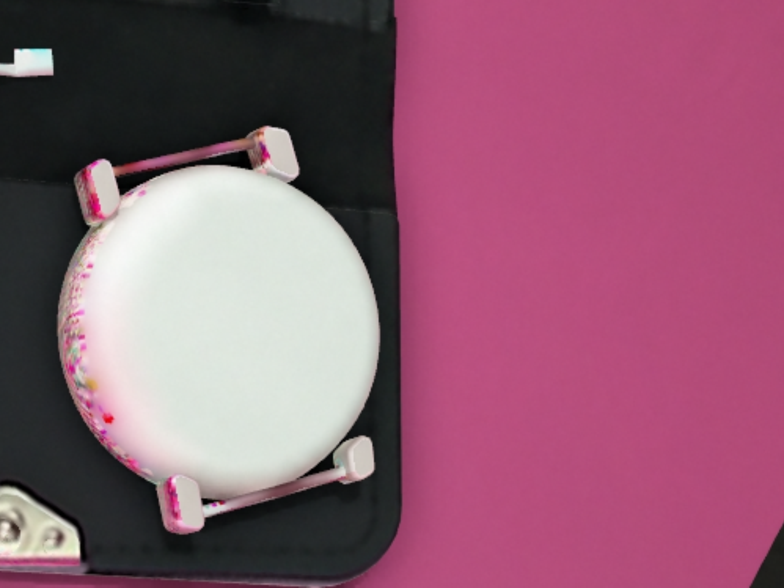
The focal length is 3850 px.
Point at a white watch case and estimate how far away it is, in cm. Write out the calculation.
Location: (170, 360)
Endpoints: (163, 155), (271, 499)
Apparent span = √((271 − 163)² + (499 − 155)²) = 361 px
True span ≈ 4.5 cm
Depth = focal length × true span / apparent span = 3850 × 4.5 / 361 = 48.0 cm
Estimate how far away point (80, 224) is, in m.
0.482
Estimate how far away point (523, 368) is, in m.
0.506
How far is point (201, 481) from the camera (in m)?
0.476
